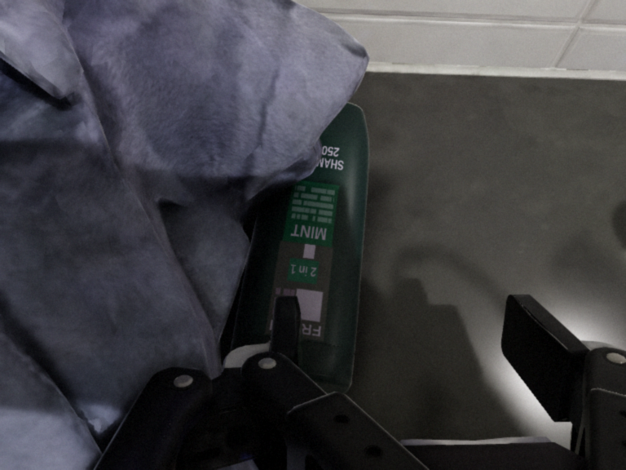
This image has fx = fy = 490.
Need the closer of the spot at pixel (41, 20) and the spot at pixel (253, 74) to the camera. spot at pixel (41, 20)
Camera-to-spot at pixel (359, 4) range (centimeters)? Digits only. 25.4
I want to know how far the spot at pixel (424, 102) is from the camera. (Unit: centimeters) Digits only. 27.7
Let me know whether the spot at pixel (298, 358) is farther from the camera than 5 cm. Yep
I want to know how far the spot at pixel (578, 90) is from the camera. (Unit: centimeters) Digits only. 28.8
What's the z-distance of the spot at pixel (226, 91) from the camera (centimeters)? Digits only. 15.8
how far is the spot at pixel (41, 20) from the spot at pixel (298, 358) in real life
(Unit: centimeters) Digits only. 9.1
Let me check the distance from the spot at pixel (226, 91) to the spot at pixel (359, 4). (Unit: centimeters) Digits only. 13.1
